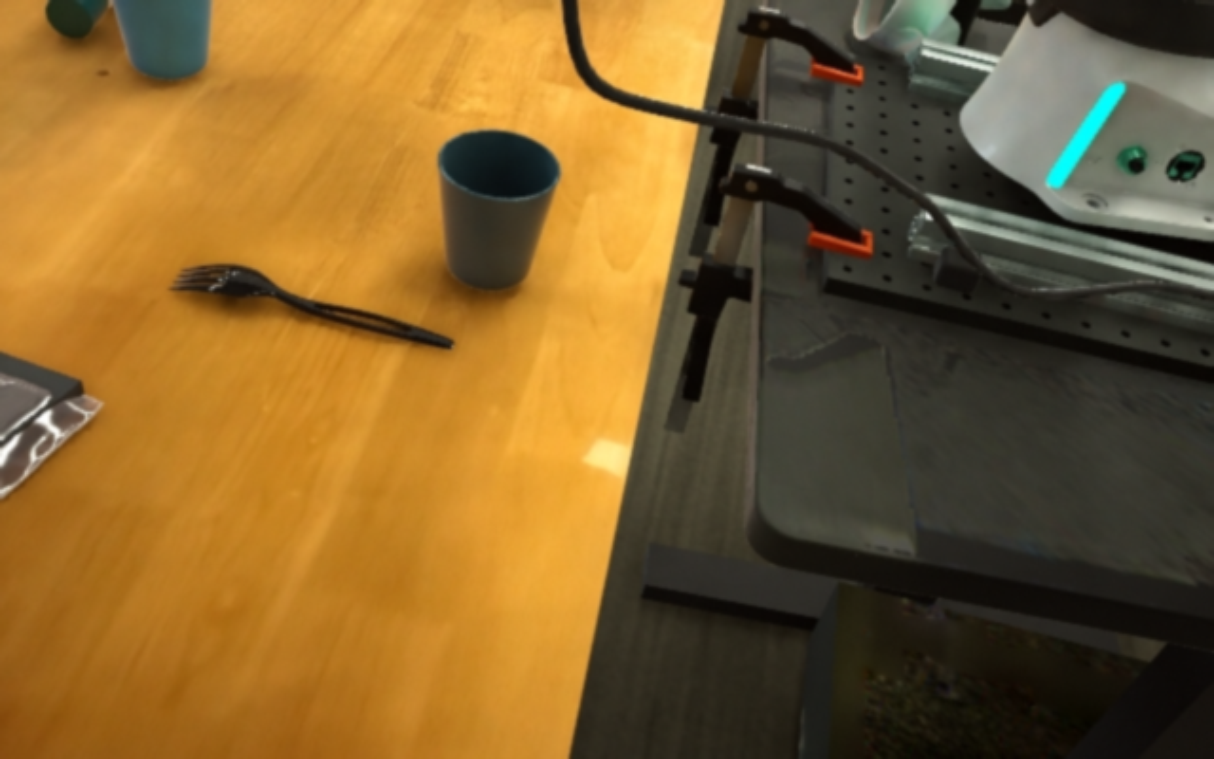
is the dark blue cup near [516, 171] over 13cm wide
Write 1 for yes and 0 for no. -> 0
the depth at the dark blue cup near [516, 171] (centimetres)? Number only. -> 76.1
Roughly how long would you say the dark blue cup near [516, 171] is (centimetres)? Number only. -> 10.2
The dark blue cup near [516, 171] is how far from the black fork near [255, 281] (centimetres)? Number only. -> 18.2
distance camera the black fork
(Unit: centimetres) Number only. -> 70.7
